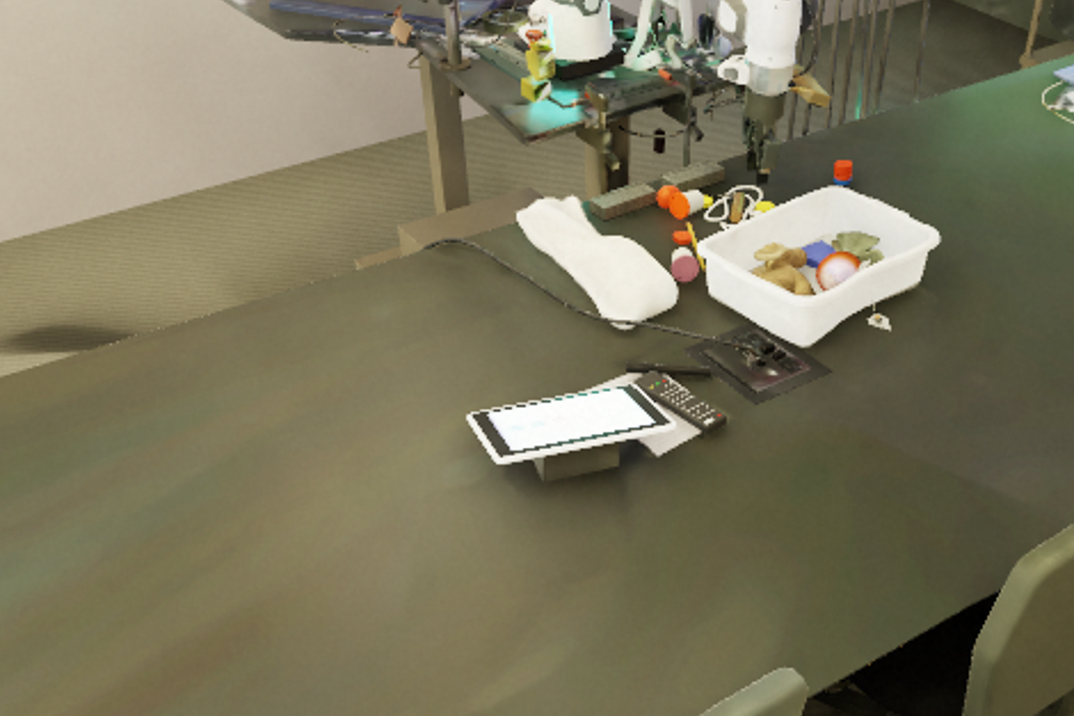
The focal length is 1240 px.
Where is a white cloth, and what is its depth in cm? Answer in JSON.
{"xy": [563, 232], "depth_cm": 227.8}
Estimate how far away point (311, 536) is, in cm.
168.7
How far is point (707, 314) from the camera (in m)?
2.130
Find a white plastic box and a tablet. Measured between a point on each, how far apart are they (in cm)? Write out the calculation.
White plastic box: pixel (835, 211), depth ≈ 229.3 cm
Tablet: pixel (622, 412), depth ≈ 180.8 cm
Difference across the image ≈ 55.8 cm
Depth difference = 229.3 - 180.8 = 48.5 cm
Distance = √(difference across the image² + depth difference²) = √(55.8² + 48.5²) = 73.9 cm
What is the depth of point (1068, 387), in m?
1.986
